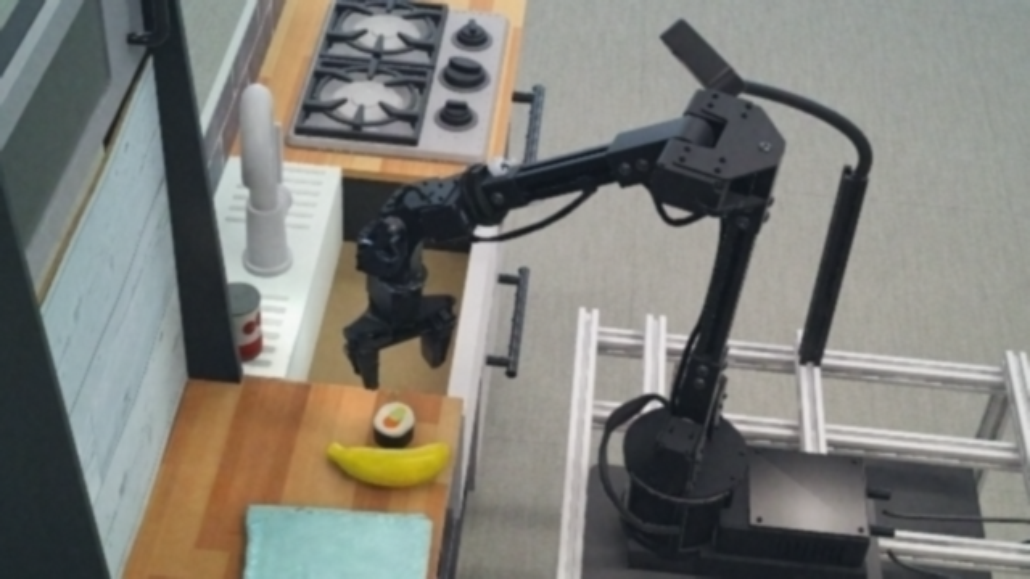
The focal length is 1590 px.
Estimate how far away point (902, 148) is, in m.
2.659
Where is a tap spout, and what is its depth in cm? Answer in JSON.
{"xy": [256, 97], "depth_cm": 137.5}
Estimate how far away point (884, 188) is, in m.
2.573
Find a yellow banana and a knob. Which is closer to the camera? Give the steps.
Yellow banana: at (374, 465), depth ≈ 133.1 cm
Knob: at (465, 73), depth ≈ 177.0 cm
Compare the depths: 133.1 < 177.0
Closer: yellow banana
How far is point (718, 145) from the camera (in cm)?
104.9
